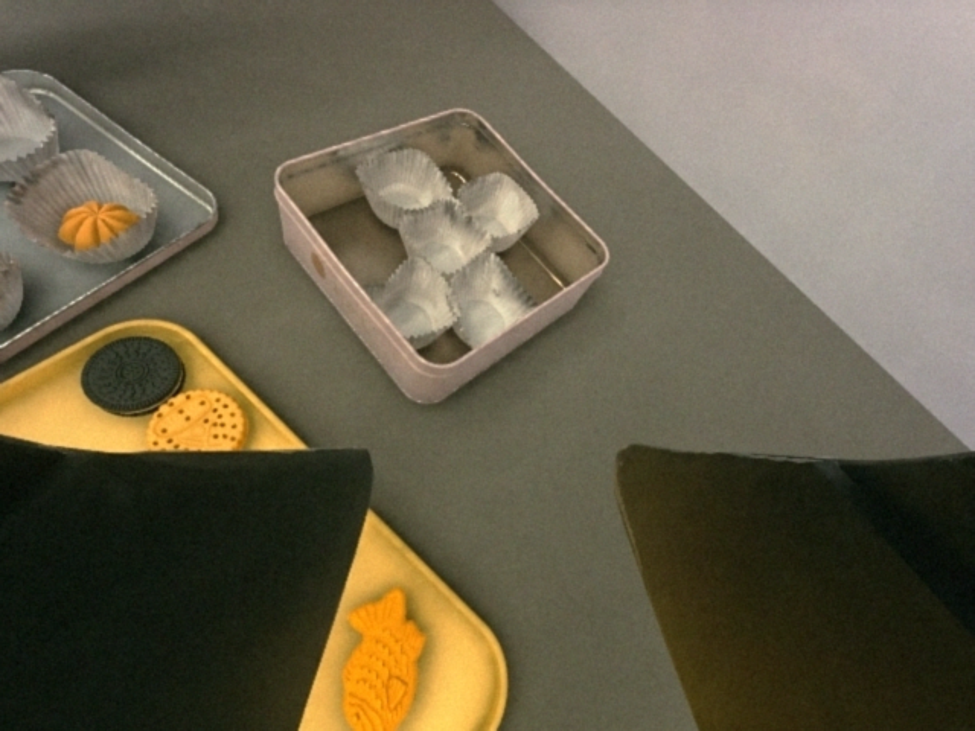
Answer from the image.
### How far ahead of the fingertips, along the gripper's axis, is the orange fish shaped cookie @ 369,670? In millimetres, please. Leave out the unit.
26

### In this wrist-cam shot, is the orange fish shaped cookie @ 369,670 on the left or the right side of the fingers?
left

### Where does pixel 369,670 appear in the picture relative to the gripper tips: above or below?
Below

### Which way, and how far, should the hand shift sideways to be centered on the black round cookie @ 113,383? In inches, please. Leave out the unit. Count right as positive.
-8.2

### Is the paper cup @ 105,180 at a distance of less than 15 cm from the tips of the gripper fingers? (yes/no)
No

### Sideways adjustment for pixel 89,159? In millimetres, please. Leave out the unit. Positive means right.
-256

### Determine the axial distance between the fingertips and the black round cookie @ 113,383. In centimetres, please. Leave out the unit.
12.4

